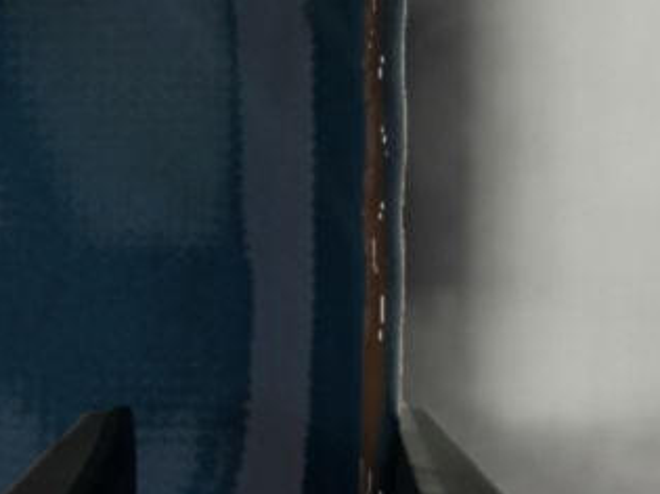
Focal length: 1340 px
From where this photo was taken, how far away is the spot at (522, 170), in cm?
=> 14.9 cm
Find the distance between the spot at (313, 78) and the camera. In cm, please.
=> 14.5 cm
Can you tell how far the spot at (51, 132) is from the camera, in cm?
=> 17.5 cm
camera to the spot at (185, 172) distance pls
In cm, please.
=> 16.5 cm
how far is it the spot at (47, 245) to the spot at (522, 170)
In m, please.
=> 0.069 m
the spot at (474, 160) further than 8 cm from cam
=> Yes
